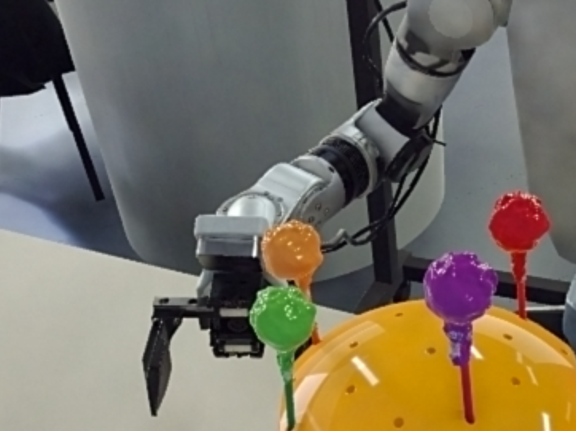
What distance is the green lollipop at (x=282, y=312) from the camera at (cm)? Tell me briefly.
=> The green lollipop at (x=282, y=312) sits about 31.5 cm away.
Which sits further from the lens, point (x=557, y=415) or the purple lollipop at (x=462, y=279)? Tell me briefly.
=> Point (x=557, y=415) is further away.
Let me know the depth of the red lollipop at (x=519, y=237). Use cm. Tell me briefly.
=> The red lollipop at (x=519, y=237) sits about 34.9 cm away.
